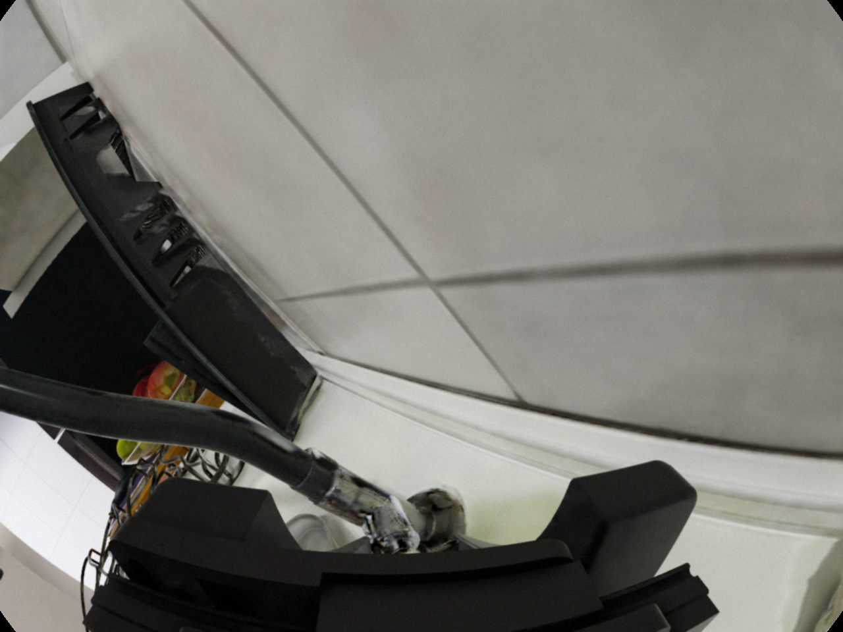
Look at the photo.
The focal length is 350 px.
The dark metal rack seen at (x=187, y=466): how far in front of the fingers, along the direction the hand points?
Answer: Approx. 0.177 metres.
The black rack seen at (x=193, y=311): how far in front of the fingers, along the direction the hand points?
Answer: Approx. 0.174 metres.
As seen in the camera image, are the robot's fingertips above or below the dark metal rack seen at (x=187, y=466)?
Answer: In the camera image, the robot's fingertips are below the dark metal rack seen at (x=187, y=466).
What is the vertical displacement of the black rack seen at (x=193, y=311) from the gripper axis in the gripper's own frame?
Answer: 0.067 metres up.
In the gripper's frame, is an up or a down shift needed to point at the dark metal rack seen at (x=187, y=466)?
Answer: It's down in the gripper's frame.
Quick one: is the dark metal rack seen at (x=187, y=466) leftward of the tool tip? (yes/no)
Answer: yes
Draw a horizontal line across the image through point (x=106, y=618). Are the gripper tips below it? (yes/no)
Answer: No.
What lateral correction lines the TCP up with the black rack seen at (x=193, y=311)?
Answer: 0.189 metres to the left or so.
